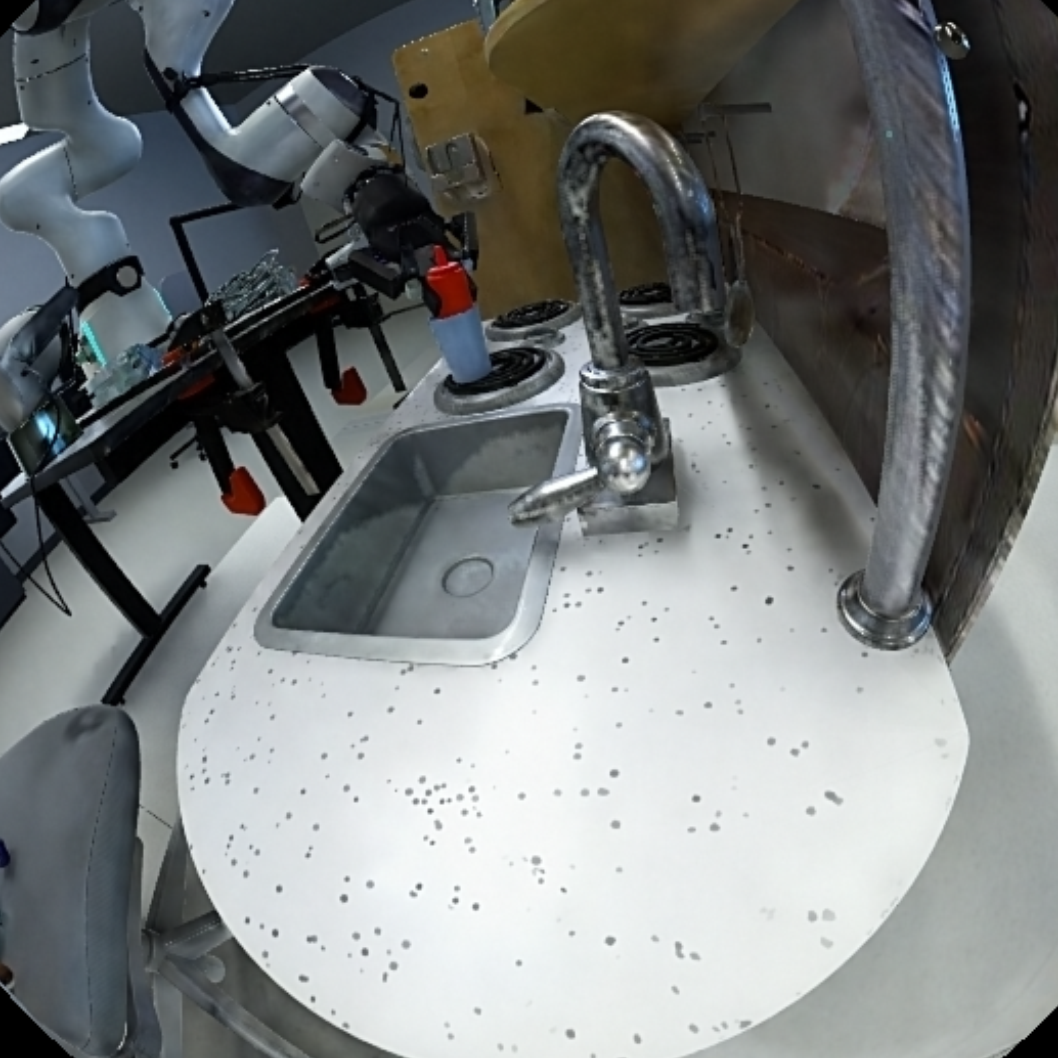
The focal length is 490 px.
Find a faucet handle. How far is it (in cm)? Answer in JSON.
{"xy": [631, 453], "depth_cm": 21.8}
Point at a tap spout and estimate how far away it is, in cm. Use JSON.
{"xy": [676, 183], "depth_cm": 12.6}
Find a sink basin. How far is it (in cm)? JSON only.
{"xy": [449, 559], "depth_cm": 38.5}
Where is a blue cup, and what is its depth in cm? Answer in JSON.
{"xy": [471, 367], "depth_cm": 43.7}
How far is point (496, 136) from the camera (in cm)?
53.9
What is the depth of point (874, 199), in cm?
11.4
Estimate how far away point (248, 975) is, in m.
0.44
